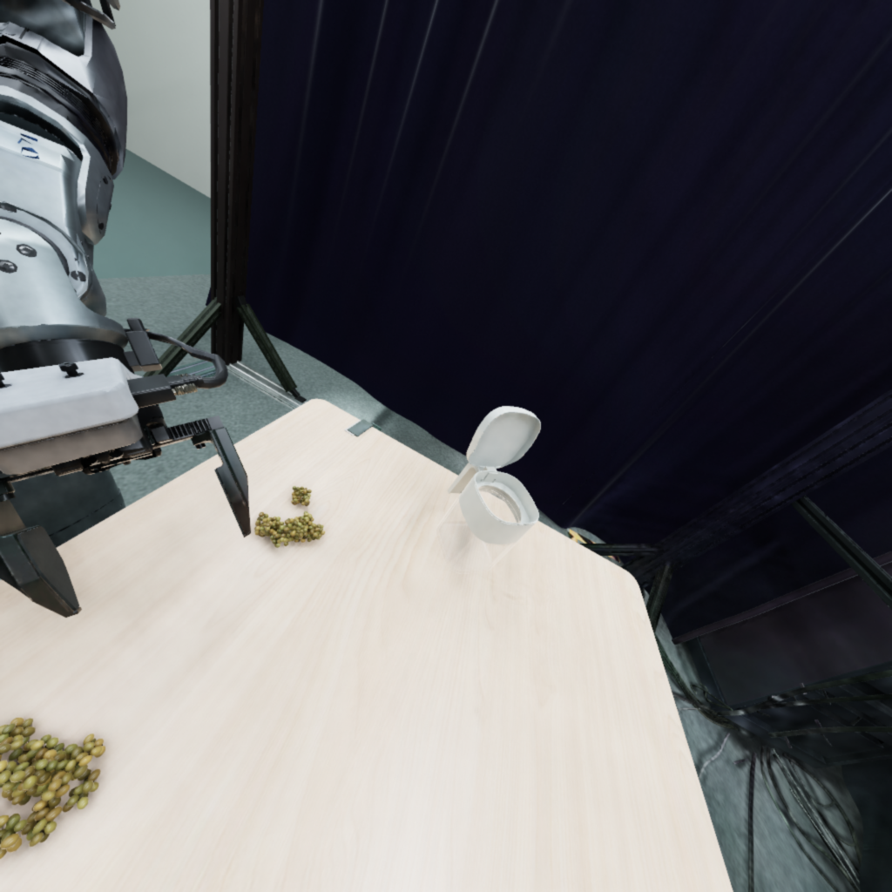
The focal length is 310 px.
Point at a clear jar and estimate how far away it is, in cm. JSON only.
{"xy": [465, 533], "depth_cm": 33.2}
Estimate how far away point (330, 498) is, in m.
0.36
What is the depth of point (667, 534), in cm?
142.7
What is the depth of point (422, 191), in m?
1.31
